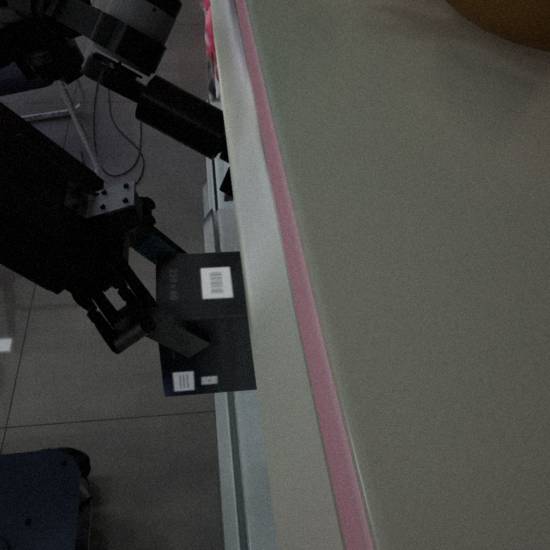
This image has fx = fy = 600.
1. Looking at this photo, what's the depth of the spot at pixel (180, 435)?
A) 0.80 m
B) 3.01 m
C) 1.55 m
C
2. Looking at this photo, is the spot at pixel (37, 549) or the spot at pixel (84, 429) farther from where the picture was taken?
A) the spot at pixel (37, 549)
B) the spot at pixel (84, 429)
B
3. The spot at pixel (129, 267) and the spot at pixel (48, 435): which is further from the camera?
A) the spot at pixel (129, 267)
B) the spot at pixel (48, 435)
B
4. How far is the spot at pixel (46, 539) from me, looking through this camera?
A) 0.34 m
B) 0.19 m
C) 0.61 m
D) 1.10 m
D
